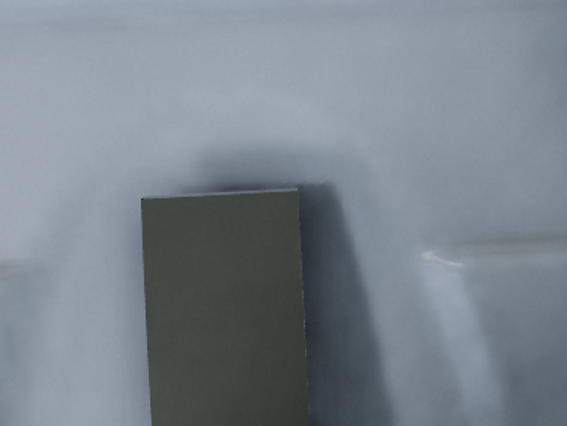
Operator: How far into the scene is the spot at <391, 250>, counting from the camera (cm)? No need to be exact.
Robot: 16cm.
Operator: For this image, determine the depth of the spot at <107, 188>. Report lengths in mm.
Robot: 156mm.
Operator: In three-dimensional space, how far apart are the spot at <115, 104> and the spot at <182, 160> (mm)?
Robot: 12mm.
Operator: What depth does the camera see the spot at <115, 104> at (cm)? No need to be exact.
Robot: 15cm.
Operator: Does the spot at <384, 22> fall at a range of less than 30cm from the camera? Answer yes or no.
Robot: Yes.
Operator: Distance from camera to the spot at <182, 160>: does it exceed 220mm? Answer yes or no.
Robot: No.
